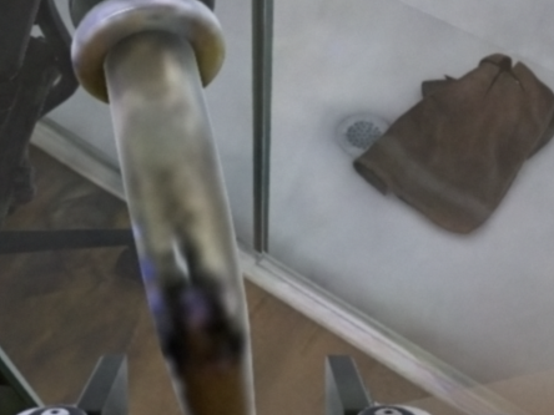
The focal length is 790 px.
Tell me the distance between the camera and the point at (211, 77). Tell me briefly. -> Roughly 168 millimeters from the viewpoint.
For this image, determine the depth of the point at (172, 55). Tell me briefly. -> Looks like 150 millimeters.
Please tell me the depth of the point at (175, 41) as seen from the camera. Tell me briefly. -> 153 millimeters or so.
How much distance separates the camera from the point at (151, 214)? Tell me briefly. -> Its depth is about 139 millimeters.
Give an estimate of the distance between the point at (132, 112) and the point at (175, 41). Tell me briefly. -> That's roughly 19 millimeters.
